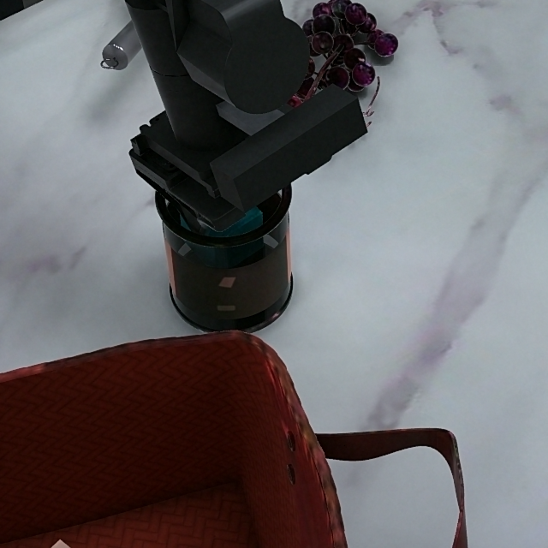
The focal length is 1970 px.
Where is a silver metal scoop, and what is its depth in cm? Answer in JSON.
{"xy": [122, 53], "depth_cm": 139.9}
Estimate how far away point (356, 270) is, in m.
1.365
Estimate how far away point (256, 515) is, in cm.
121.8
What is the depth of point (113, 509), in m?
1.232
